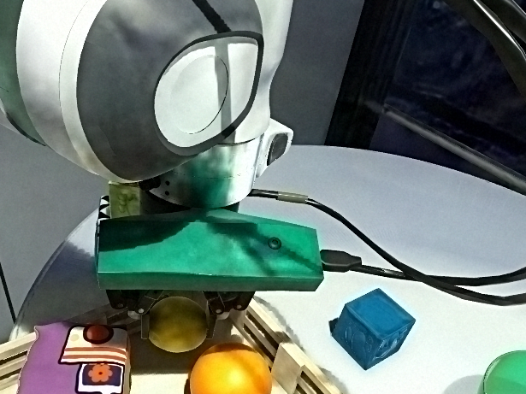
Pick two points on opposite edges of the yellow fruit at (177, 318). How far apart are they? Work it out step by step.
Physical size: about 5.2 cm
Opposite edges: (177, 296), (177, 351)
Size in pixels = 351 - 296 = 55 px
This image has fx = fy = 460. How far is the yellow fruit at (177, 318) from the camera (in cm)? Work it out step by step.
Distance = focal length * physical size / size in pixels = 460 * 5.2 / 55 = 43.5 cm
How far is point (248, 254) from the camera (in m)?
0.277
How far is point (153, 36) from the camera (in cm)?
16.7
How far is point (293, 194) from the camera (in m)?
0.356
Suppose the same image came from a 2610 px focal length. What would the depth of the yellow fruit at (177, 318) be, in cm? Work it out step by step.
Distance = focal length * physical size / size in pixels = 2610 * 5.2 / 55 = 246.8 cm
